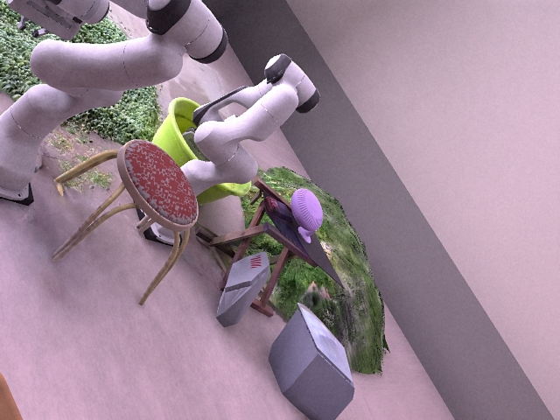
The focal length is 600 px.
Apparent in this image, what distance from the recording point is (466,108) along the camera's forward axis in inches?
142.93

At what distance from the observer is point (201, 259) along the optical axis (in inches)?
86.81

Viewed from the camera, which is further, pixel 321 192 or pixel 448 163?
pixel 448 163

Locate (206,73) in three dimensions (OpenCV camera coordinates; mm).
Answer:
(-428, -794, 3474)

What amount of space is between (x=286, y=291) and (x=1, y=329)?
1339mm

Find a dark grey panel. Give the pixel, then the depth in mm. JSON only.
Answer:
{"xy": [321, 259], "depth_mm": 2255}

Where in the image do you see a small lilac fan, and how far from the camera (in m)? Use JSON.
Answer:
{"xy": [303, 200], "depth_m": 2.140}

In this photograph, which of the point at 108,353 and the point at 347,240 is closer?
the point at 108,353

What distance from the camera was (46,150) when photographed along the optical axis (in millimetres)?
1809

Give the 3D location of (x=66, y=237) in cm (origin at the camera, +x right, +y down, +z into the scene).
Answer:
(-59.0, 7.6, 166.1)

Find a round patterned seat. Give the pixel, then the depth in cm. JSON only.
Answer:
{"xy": [164, 197], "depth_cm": 164.1}

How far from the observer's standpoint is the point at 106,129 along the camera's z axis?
213.0cm

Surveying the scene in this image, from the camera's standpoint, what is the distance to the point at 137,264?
1.86 m

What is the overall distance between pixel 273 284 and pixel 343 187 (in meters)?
1.71

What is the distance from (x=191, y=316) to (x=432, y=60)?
2508mm

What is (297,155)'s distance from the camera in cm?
405.1

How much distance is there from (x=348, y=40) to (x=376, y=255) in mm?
1419

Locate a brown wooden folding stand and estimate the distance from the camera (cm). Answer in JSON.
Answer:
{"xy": [216, 242], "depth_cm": 228.1}

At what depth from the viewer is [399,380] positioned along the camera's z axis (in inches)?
126.35

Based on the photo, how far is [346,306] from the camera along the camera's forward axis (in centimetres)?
269.8

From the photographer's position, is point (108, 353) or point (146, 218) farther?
point (146, 218)
